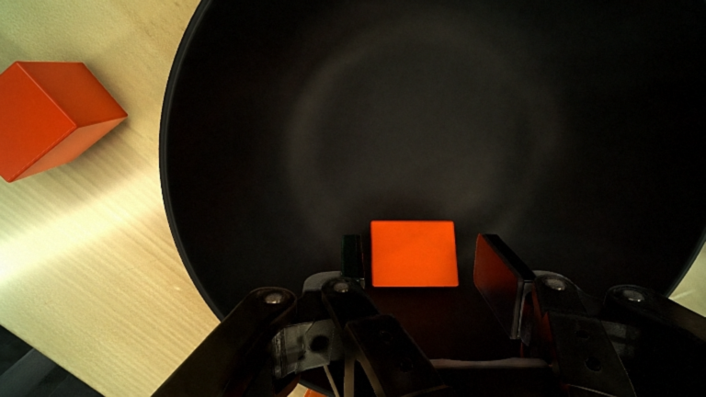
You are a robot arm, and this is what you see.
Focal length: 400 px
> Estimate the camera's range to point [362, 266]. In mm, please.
128 mm
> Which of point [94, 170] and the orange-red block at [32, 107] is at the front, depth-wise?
The orange-red block at [32, 107]
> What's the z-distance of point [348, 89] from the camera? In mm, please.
170 mm
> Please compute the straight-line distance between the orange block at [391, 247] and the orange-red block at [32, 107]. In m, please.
0.141 m
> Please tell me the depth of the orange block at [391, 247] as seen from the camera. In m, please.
0.171 m
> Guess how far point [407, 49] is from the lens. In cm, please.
16.6 cm
